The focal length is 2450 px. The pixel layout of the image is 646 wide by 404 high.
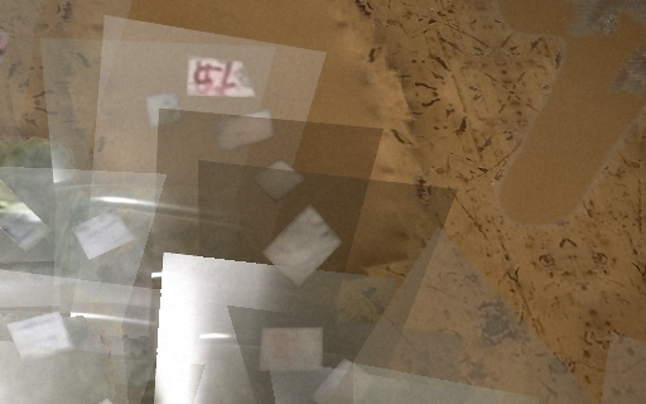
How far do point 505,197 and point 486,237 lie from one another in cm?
3.2

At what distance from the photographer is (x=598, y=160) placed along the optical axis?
1.294m

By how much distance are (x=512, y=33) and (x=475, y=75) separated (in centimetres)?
4.4

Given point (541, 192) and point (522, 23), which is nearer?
point (541, 192)

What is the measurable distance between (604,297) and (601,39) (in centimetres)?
19.1

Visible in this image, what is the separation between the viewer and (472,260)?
1227mm

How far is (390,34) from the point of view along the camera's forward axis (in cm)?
132.8

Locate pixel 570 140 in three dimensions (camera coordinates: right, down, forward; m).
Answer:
(0.132, -0.032, 1.300)

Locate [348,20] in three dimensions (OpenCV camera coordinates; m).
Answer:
(0.014, -0.098, 1.329)

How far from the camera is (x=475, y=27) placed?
134.6cm

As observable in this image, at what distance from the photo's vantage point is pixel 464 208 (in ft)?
4.103

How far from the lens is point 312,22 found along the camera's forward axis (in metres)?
1.322

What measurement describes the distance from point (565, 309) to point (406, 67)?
0.175 m

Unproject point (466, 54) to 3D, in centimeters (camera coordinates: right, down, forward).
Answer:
(7.8, -8.0, 132.9)

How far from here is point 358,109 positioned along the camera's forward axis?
4.213ft

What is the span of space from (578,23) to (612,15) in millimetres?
23

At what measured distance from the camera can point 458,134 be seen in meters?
1.286

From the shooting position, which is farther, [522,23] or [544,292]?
[522,23]

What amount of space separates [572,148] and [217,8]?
0.204 meters

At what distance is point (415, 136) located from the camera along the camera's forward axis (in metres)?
1.279
